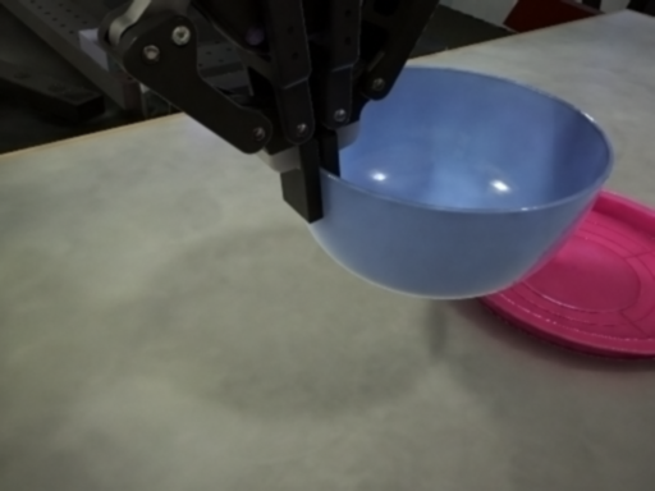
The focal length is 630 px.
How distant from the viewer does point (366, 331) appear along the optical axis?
34.9cm

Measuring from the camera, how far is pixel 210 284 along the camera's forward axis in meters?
0.372

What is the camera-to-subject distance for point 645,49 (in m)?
0.797

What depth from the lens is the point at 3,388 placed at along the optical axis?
300 millimetres

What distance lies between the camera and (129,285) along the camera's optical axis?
1.200 ft

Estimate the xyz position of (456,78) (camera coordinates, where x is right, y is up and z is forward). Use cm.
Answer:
(7.1, 9.2, 34.5)

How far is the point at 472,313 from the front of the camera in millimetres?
367

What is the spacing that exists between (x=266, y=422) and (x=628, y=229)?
30.3cm

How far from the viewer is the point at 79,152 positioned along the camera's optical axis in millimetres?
485

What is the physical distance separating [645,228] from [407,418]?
252mm

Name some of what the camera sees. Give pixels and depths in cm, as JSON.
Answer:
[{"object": "blue bowl", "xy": [431, 224], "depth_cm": 23.2}]

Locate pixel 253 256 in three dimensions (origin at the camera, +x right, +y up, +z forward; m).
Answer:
(-0.047, -0.007, 0.396)

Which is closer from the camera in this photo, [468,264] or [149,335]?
[468,264]

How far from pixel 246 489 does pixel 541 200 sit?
20.1 cm

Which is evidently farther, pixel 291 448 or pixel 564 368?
pixel 564 368

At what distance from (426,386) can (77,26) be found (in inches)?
23.80

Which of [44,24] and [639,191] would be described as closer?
[639,191]

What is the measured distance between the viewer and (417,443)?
0.958 feet
